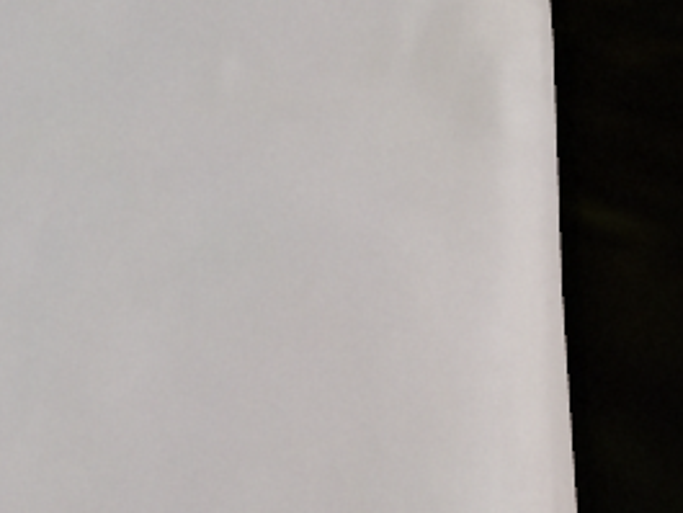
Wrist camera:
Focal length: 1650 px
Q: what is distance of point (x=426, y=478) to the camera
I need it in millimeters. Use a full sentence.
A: In camera coordinates, point (x=426, y=478) has a depth of 225 millimeters.
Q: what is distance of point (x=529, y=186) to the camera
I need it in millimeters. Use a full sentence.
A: In camera coordinates, point (x=529, y=186) has a depth of 245 millimeters.
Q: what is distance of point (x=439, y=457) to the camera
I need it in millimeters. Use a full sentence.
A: In camera coordinates, point (x=439, y=457) has a depth of 226 millimeters.
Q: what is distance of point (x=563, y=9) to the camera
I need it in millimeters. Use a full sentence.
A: In camera coordinates, point (x=563, y=9) has a depth of 263 millimeters.
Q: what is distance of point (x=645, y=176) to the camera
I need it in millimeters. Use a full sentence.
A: In camera coordinates, point (x=645, y=176) has a depth of 247 millimeters.
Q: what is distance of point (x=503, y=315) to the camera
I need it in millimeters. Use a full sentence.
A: In camera coordinates, point (x=503, y=315) has a depth of 235 millimeters.
